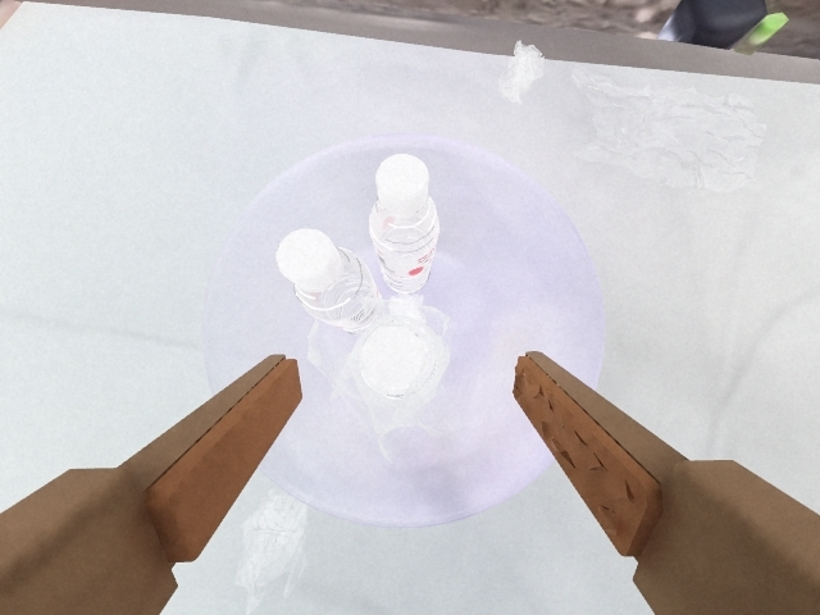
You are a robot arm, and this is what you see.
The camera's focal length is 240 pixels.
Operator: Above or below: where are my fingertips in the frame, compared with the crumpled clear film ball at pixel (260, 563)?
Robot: above
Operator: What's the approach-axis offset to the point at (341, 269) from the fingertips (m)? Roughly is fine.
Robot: 0.10 m
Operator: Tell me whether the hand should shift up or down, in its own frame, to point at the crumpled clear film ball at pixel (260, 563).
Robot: down
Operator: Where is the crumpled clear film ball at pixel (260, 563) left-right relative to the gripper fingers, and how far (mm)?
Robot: left by 127 mm
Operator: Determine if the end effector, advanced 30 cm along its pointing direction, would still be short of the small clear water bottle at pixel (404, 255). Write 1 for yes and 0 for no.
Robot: 0
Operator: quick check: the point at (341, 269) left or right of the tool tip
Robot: left
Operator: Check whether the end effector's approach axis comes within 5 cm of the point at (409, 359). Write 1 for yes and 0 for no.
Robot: 1
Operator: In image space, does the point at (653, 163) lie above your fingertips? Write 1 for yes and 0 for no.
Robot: 1
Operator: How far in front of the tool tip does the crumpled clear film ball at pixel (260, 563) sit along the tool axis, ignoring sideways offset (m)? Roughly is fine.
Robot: 0.08 m
